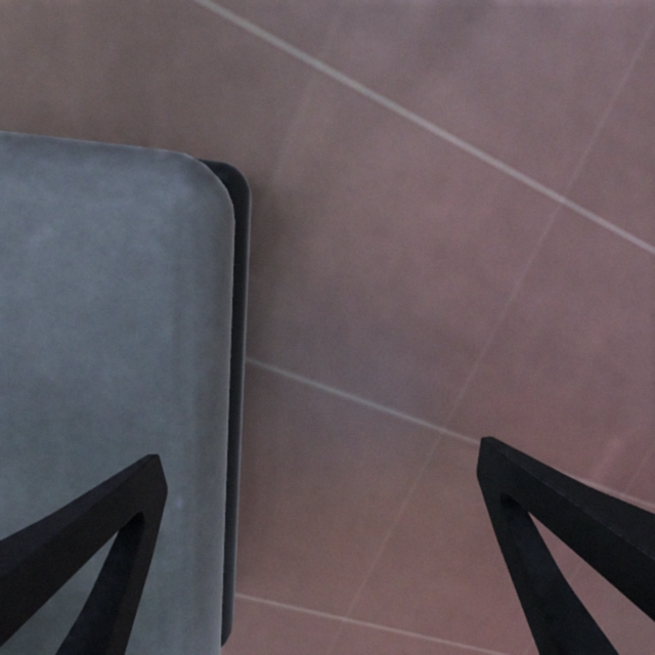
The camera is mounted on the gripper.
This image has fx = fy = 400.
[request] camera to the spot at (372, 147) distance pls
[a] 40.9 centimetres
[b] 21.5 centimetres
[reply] a
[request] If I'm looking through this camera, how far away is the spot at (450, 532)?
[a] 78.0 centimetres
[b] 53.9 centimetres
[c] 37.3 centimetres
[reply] b
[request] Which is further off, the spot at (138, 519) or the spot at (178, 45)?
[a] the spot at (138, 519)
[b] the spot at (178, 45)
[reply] b
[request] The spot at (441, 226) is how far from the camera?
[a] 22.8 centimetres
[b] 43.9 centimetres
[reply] b
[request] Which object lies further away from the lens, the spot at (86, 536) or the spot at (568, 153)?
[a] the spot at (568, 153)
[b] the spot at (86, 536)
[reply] a
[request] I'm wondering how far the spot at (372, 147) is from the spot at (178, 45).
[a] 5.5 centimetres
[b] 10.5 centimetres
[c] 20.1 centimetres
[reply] c
